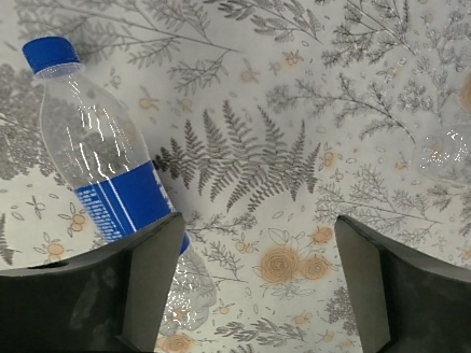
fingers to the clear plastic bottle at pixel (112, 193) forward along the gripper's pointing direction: 3.2 cm
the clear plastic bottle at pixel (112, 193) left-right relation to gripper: left
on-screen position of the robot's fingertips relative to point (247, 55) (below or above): below
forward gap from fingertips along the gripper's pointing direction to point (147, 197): 3.8 cm
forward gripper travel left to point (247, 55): 15.2 cm
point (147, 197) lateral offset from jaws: 8.1 cm left
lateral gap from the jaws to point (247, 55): 1.0 cm left
